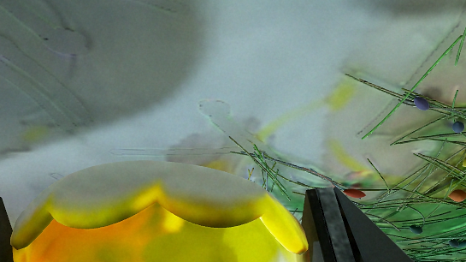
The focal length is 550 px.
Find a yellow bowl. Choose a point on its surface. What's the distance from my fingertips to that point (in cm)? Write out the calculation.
Where the fingertips would meet: at (162, 235), depth ≈ 10.5 cm
Yellow bowl: at (235, 230), depth ≈ 11.5 cm
Forward = object depth − fingertip depth = 11.5 − 10.5 = 1.0 cm
Right of the fingertips ≈ 1.5 cm
Down from the fingertips ≈ 0.0 cm
Straight-line distance = √(forward² + right² + down²) = √(1.0² + 1.5² + 0.0²) = 1.8 cm
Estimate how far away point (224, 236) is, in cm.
11.6
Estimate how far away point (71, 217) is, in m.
0.076
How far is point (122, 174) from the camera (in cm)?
8.1
